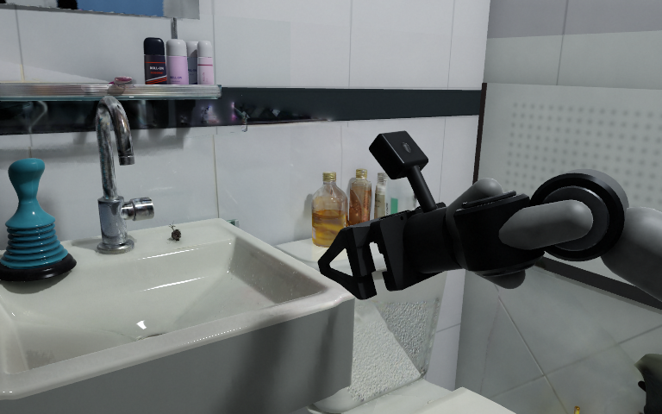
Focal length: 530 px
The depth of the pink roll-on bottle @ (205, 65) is 87.6 centimetres.
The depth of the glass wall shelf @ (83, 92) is 76.0 centimetres.
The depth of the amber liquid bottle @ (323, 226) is 106.8 centimetres.
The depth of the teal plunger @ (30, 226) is 68.2 centimetres.
